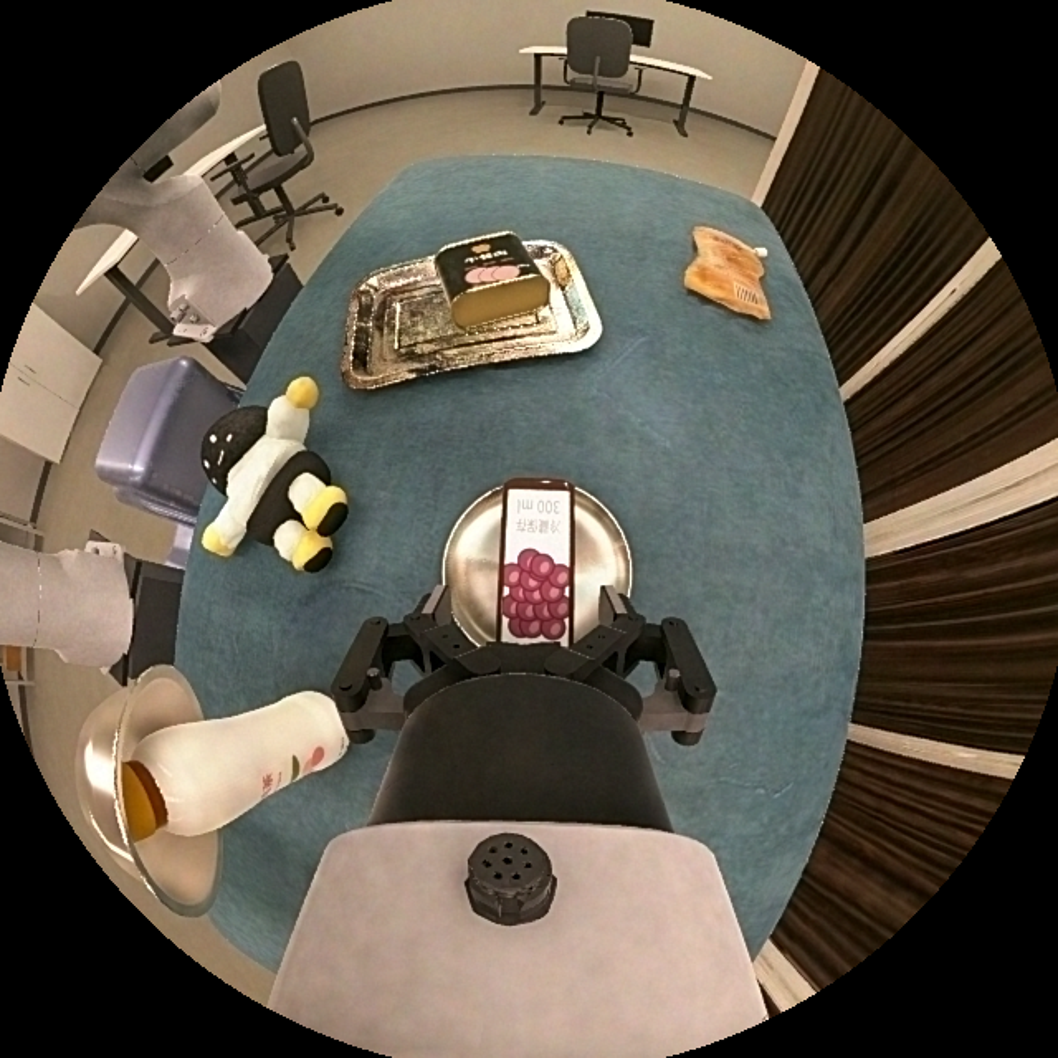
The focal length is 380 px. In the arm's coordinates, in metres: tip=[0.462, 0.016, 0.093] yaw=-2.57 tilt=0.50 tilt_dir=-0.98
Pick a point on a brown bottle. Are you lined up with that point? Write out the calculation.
Brown bottle: pixel (539, 526)
Where the gripper would land: (525, 597)
Error right in the image ≈ 0.009 m
Error up in the image ≈ 0.045 m
Image right, in the arm's axes = (cos(yaw), sin(yaw)) = (cos(-2.57), sin(-2.57)) = (-0.841, -0.541)
Image up, in the arm's axes = (-sin(yaw), cos(yaw)) = (0.541, -0.841)
Move = error right * image right + error up * image up = 0.009 * (-0.841, -0.541) + 0.045 * (0.541, -0.841) = (0.017, -0.043) m
Target = tip + move = (0.462, 0.016) + (0.017, -0.043) = (0.479, -0.027) m
Length of the move = sqrt(0.017^2 + (-0.043)^2) = 0.046 m
Lined up (within 0.02 m)? 0.046 >= 0.02, so no
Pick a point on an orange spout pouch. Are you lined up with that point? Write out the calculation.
Orange spout pouch: pixel (733, 285)
Where the gripper would land: (525, 597)
Error right in the image ≈ 0.248 m
Error up in the image ≈ 0.350 m
Image right, in the arm's axes = (cos(yaw), sin(yaw)) = (cos(-2.57), sin(-2.57)) = (-0.841, -0.541)
Image up, in the arm's axes = (-sin(yaw), cos(yaw)) = (0.541, -0.841)
Move = error right * image right + error up * image up = 0.248 * (-0.841, -0.541) + 0.350 * (0.541, -0.841) = (-0.019, -0.429) m
Target = tip + move = (0.462, 0.016) + (-0.019, -0.429) = (0.443, -0.413) m
Length of the move = sqrt((-0.019)^2 + (-0.429)^2) = 0.429 m
Lined up (within 0.02 m)? 0.429 >= 0.02, so no
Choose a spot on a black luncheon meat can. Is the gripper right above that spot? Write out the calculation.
Black luncheon meat can: pixel (503, 293)
Where the gripper would land: (525, 597)
Error right in the image ≈ -0.021 m
Error up in the image ≈ 0.274 m
Image right, in the arm's axes = (cos(yaw), sin(yaw)) = (cos(-2.57), sin(-2.57)) = (-0.841, -0.541)
Image up, in the arm's axes = (-sin(yaw), cos(yaw)) = (0.541, -0.841)
Move = error right * image right + error up * image up = -0.021 * (-0.841, -0.541) + 0.274 * (0.541, -0.841) = (0.166, -0.219) m
Target = tip + move = (0.462, 0.016) + (0.166, -0.219) = (0.628, -0.203) m
Length of the move = sqrt(0.166^2 + (-0.219)^2) = 0.275 m
Lined up (within 0.02 m)? 0.275 >= 0.02, so no
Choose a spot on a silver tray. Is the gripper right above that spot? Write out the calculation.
Silver tray: pixel (392, 347)
Where the gripper would land: (525, 597)
Error right in the image ≈ -0.137 m
Error up in the image ≈ 0.246 m
Image right, in the arm's axes = (cos(yaw), sin(yaw)) = (cos(-2.57), sin(-2.57)) = (-0.841, -0.541)
Image up, in the arm's axes = (-sin(yaw), cos(yaw)) = (0.541, -0.841)
Move = error right * image right + error up * image up = -0.137 * (-0.841, -0.541) + 0.246 * (0.541, -0.841) = (0.248, -0.133) m
Target = tip + move = (0.462, 0.016) + (0.248, -0.133) = (0.710, -0.117) m
Length of the move = sqrt(0.248^2 + (-0.133)^2) = 0.281 m
Lined up (within 0.02 m)? 0.281 >= 0.02, so no
